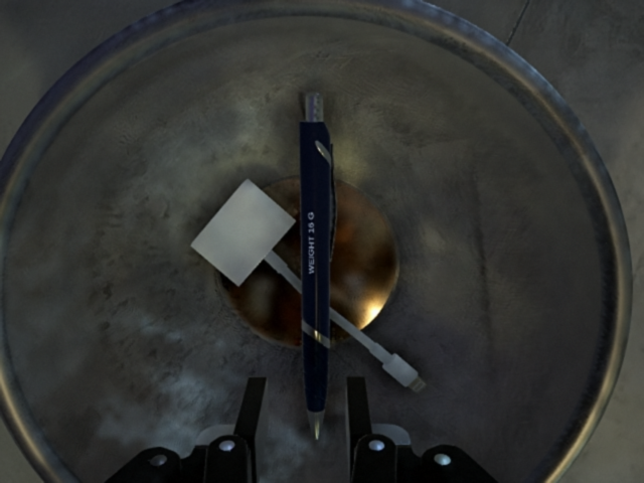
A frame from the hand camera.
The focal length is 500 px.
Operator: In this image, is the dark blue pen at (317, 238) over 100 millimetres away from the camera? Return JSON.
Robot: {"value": true}
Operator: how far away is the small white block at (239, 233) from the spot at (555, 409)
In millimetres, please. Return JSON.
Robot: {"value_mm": 133}
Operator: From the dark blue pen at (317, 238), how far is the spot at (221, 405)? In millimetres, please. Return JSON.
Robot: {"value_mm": 90}
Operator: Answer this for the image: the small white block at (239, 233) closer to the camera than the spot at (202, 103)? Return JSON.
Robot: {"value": false}
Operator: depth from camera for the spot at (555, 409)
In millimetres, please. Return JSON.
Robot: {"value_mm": 169}
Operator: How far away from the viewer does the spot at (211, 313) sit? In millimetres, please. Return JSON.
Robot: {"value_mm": 224}
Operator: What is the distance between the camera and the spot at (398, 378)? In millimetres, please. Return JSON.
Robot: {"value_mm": 213}
